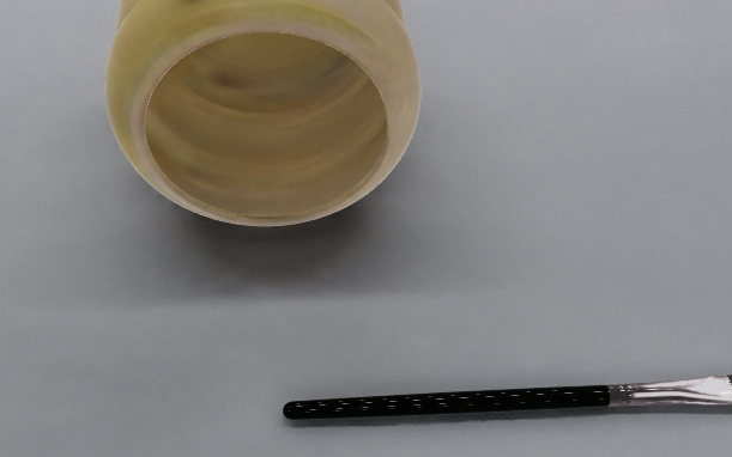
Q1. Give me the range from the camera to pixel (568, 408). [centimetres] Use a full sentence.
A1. Pixel (568, 408) is at a depth of 23.5 centimetres.

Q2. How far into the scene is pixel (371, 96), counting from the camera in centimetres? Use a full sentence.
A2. Measured from the camera, pixel (371, 96) is 30.4 centimetres away.

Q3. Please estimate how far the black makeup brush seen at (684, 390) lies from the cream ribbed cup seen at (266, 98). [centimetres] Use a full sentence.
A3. The real-world distance between the black makeup brush seen at (684, 390) and the cream ribbed cup seen at (266, 98) is approximately 20.6 centimetres.

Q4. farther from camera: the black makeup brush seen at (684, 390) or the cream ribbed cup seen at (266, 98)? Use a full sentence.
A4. Between the black makeup brush seen at (684, 390) and the cream ribbed cup seen at (266, 98), the one lying at greater depth is the cream ribbed cup.

